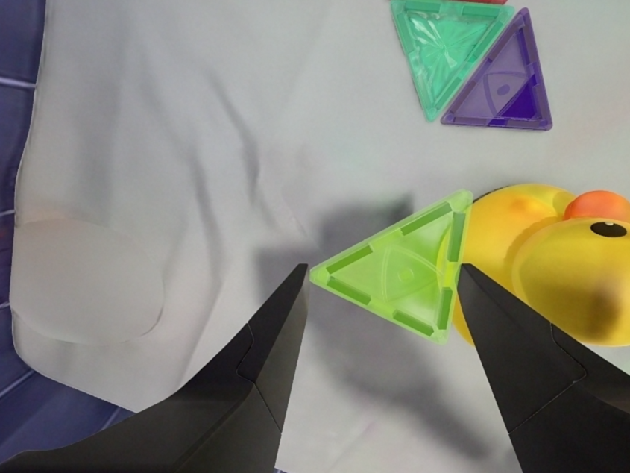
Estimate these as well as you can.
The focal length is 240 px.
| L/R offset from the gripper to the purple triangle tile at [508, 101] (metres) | right 0.09 |
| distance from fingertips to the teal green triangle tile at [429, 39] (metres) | 0.15 |
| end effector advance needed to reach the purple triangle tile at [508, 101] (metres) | 0.10 |
